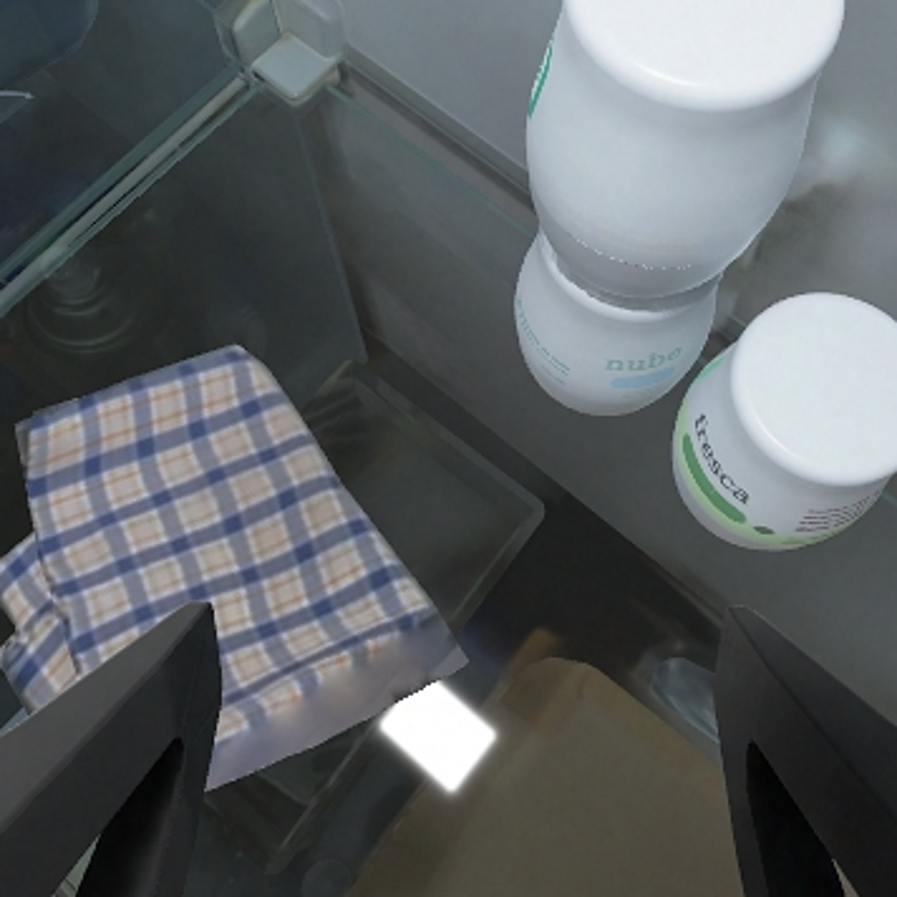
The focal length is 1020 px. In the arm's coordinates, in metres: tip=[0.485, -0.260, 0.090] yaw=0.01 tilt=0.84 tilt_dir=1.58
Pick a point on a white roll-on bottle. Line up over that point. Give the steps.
White roll-on bottle: at (752, 427)
Where the gripper would land: (473, 710)
Gap right in the image ≈ 0.061 m
Gap up in the image ≈ 0.056 m
Image right, in the arm's axes = (cos(yaw), sin(yaw)) = (cos(0.01), sin(0.01)) = (1.000, 0.010)
Image up, in the arm's axes = (-sin(yaw), cos(yaw)) = (-0.010, 1.000)
Move = gap right × image right + gap up × image up = 0.061 × (1.000, 0.010) + 0.056 × (-0.010, 1.000) = (0.060, 0.057) m
New position = tip + move = (0.485, -0.260) + (0.060, 0.057) = (0.545, -0.203) m
Length of the move = √(0.060² + 0.057²) = 0.083 m
Lined up already (within 0.02 m)? 0.083 ≥ 0.02, so no
